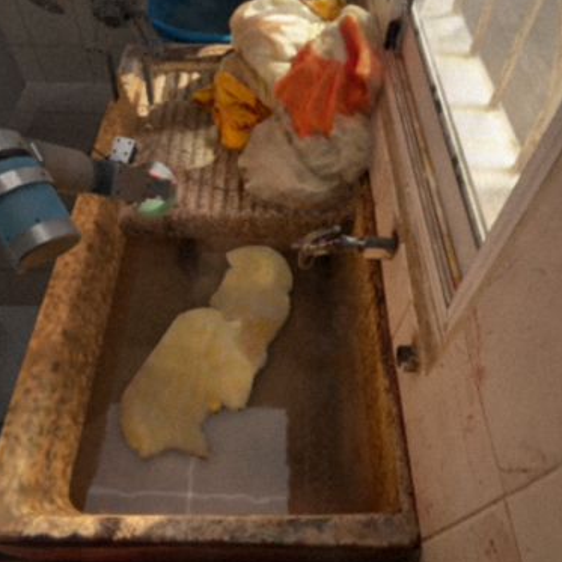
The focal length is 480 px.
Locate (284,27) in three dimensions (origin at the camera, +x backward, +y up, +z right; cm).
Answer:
(-88.3, 43.4, 0.6)

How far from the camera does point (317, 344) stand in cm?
79.0

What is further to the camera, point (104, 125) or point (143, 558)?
point (104, 125)

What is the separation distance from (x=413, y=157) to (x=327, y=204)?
218 mm

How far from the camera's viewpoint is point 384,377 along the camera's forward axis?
0.646 m

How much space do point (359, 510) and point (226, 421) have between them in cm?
22.8

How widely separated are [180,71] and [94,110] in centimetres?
152.6

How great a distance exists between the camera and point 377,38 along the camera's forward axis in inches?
33.61

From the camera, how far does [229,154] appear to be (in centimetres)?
98.8

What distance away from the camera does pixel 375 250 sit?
0.676 meters

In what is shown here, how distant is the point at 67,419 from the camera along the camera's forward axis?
651mm

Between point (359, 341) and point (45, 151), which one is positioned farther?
point (359, 341)

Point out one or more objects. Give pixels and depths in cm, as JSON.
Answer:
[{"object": "cream cloth", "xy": [344, 154], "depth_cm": 84.1}, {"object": "yellow cloth", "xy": [180, 365], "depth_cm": 74.3}]

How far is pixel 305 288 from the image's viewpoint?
862 mm

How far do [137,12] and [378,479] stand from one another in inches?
30.23

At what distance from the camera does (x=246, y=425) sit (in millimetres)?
698

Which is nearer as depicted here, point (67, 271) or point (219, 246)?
point (67, 271)

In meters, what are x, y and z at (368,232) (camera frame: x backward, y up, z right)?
(-0.805, 0.076, 0.145)
